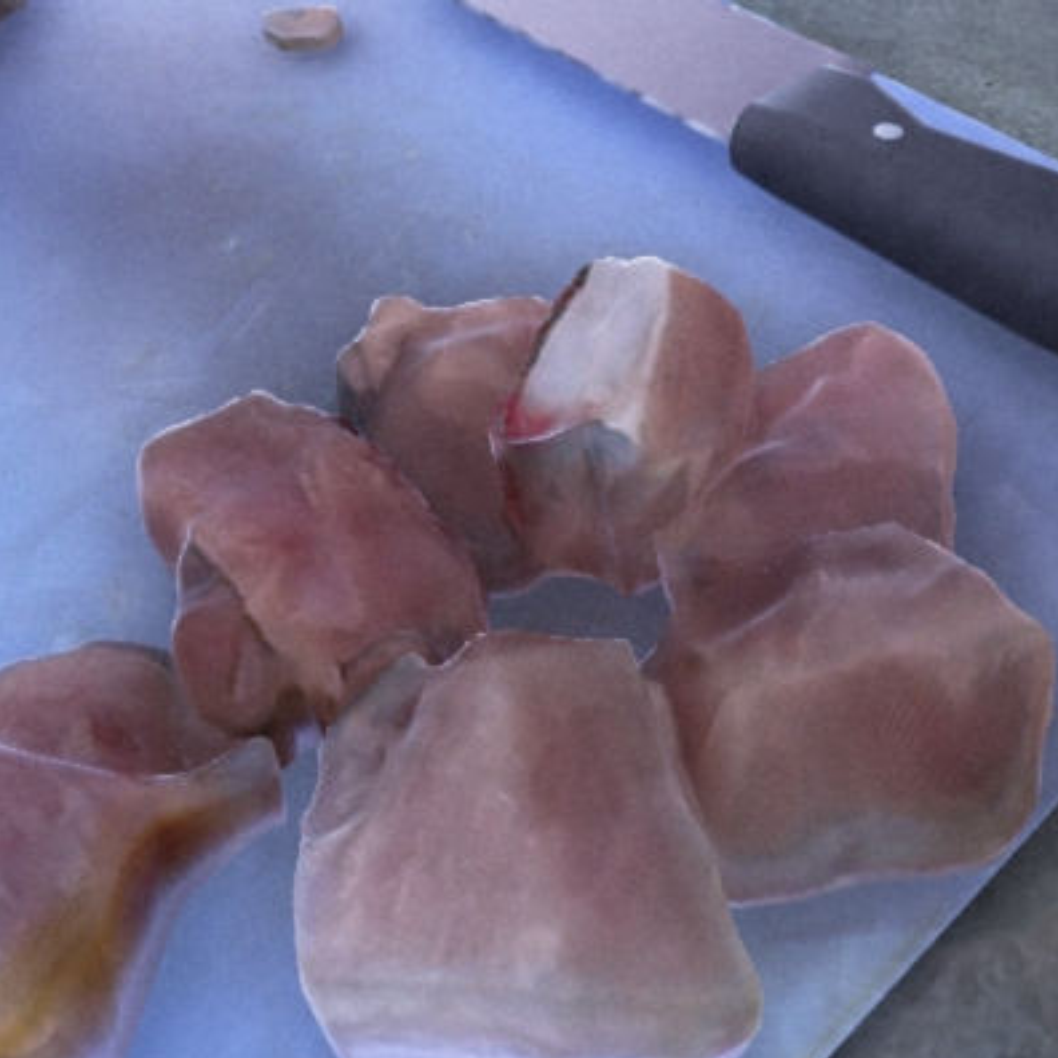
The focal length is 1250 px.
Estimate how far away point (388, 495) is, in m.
0.131
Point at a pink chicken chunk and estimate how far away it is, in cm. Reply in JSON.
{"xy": [276, 498], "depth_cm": 12.8}
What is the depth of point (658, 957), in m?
0.096
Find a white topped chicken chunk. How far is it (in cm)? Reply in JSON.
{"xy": [605, 362], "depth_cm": 12.6}
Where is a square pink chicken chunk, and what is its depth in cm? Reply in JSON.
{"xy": [466, 872], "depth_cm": 9.9}
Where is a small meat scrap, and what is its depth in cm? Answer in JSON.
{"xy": [289, 22], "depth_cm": 21.1}
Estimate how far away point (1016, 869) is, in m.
0.121
